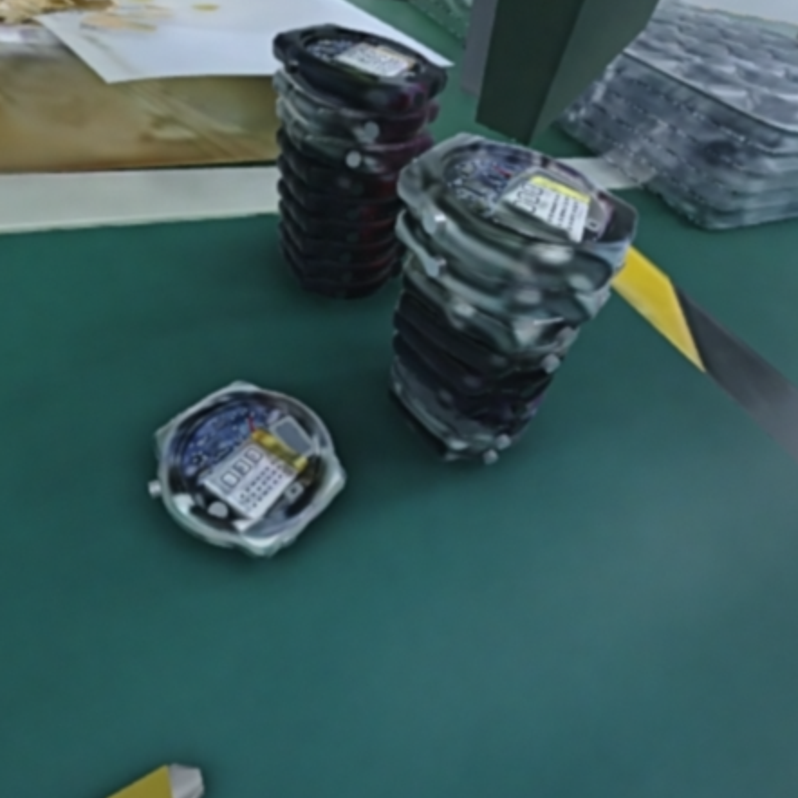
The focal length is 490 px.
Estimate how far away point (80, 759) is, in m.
0.092
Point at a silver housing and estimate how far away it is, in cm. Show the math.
Pixel: (231, 466)
Edge pixels: (184, 527), (304, 406)
Apparent span = √((304 − 184)² + (527 − 406)²) = 170 px
Actual span ≈ 4.3 cm
Distance from the camera = focal length × actual span ÷ apparent span = 490 × 4.3 ÷ 170 = 12.4 cm
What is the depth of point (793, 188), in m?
0.327
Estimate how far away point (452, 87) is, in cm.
41.6
